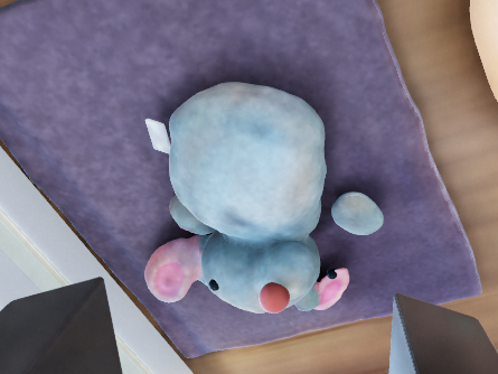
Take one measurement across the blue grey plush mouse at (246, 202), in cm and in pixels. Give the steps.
True size ≈ 5.5 cm
Edge pixels: (246, 310), (248, 83)
Apparent size = sqrt((248 - 246)^2 + (310 - 83)^2) = 227 px
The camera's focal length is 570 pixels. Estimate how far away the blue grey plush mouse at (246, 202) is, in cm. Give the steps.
Distance from the camera = focal length * true size / apparent size = 570 * 5.5 / 227 = 13.8 cm
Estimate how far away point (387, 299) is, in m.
0.177
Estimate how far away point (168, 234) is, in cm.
15.8
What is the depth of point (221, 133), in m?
0.120
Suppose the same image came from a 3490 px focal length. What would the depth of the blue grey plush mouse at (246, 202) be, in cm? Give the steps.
Distance from the camera = focal length * true size / apparent size = 3490 * 5.5 / 227 = 84.6 cm
